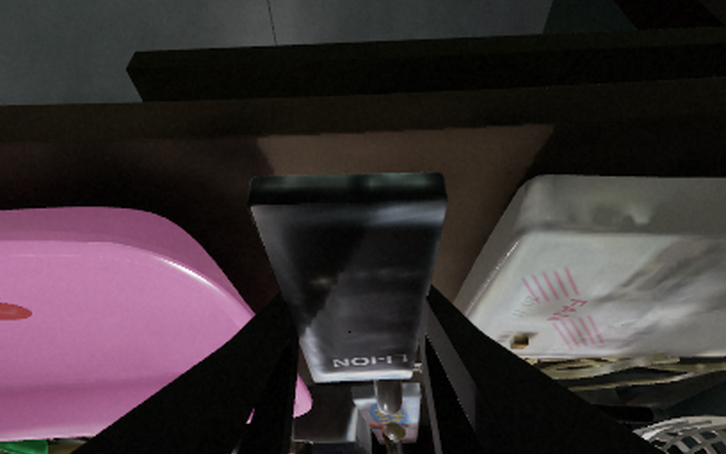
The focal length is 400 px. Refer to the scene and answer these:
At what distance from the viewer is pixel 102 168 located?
5.93 inches

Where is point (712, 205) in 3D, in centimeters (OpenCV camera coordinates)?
(12.5, -0.7, 14.3)

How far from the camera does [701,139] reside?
5.82 inches

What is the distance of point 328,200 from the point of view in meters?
0.07

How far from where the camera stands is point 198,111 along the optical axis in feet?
0.50

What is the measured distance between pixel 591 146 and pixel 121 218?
0.17m

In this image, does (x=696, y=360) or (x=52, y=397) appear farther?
(x=696, y=360)

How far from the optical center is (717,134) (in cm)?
14.6

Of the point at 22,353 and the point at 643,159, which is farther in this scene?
the point at 22,353

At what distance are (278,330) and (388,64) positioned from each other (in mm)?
102

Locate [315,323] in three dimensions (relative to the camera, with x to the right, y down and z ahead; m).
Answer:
(-0.013, 0.027, 0.108)

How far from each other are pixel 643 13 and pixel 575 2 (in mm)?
337

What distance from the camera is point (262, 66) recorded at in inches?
5.83

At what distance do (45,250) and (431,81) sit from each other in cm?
13.8

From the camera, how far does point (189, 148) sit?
0.477 feet

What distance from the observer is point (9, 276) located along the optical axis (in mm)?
195

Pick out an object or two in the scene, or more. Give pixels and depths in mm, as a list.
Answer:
- battery (365, 278): 93 mm

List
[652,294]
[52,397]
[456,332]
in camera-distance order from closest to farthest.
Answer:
[456,332] → [652,294] → [52,397]
